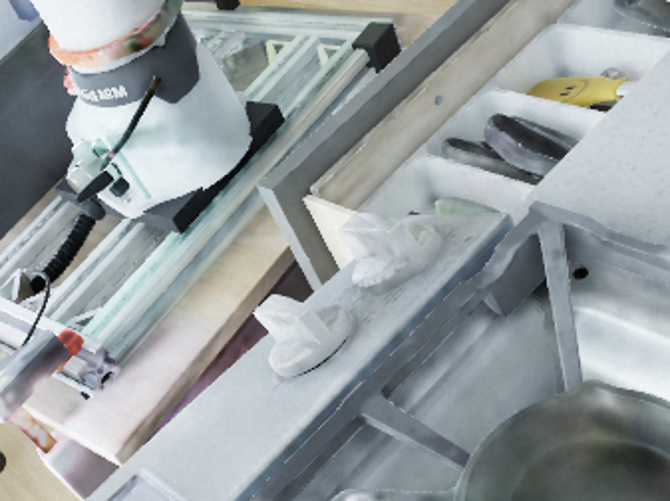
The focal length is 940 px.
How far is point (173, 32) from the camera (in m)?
0.842
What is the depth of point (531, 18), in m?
0.849
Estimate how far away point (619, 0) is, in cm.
87.3
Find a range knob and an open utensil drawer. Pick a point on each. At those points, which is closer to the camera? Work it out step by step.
Range knob: at (305, 336), depth ≈ 50.8 cm
Open utensil drawer: at (329, 179), depth ≈ 77.3 cm
Comparison: 50.8 < 77.3
Closer to the camera: range knob
